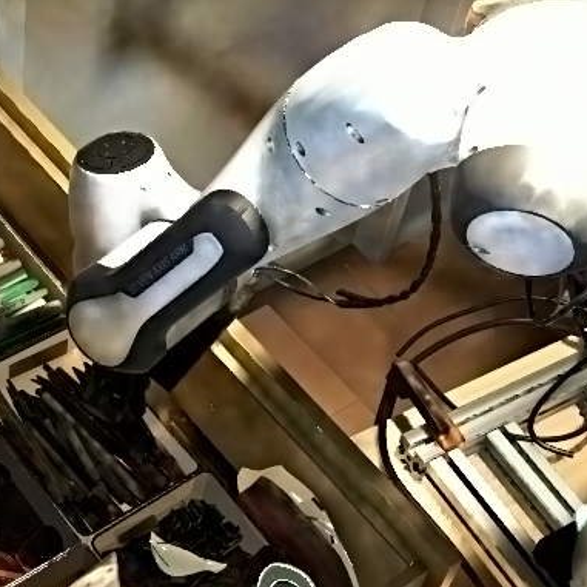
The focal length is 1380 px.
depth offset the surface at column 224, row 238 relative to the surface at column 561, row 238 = 15.3 cm
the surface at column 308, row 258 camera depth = 268.0 cm
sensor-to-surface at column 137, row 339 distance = 110.0 cm
